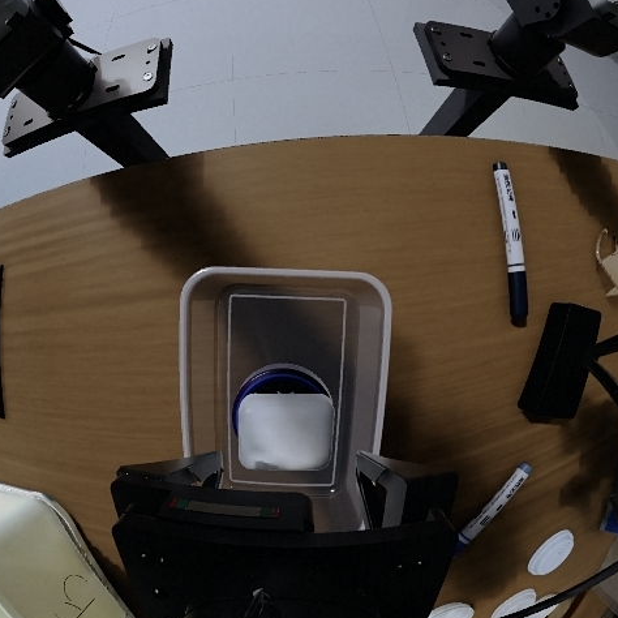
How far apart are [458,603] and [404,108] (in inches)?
66.71

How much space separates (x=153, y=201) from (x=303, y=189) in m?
0.13

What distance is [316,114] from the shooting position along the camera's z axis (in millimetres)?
1262

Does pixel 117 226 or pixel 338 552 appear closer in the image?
pixel 338 552

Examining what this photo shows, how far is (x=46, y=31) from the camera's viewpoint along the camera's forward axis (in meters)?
0.10

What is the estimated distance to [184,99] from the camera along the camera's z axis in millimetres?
1226

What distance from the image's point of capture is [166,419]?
249 millimetres

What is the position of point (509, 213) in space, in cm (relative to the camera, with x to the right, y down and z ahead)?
(17.9, -8.1, 24.1)

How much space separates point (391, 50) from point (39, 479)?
1993mm

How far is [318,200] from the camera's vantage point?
24.7cm

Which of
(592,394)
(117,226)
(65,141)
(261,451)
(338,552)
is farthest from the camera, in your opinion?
(65,141)

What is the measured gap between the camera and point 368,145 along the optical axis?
0.807 ft

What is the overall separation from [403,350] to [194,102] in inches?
59.96

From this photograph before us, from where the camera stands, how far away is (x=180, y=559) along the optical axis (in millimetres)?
69

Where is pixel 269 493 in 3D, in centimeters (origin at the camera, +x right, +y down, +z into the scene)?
(-1.2, 6.1, 9.4)

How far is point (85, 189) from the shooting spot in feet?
0.77

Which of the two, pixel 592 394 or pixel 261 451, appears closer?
pixel 261 451
